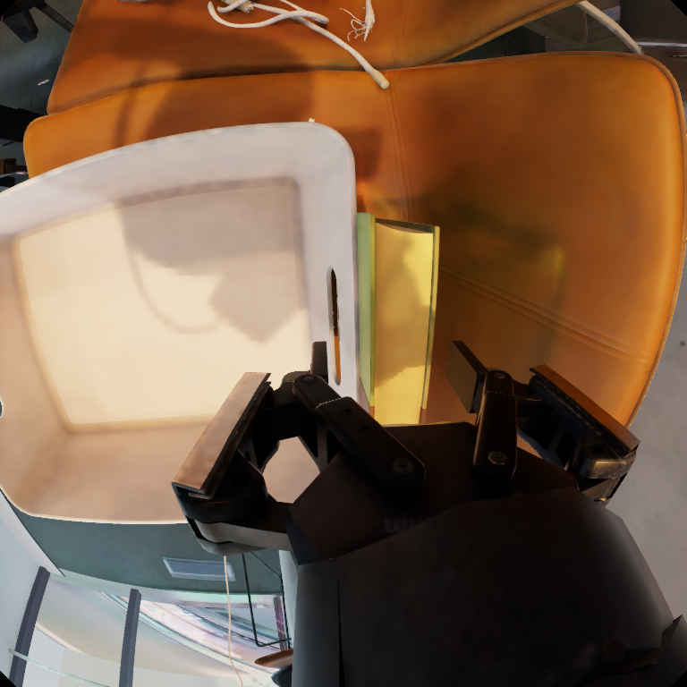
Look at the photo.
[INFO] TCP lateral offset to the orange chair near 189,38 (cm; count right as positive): -18
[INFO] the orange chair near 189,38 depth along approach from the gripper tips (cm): 16
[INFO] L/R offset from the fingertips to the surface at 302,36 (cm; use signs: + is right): -6
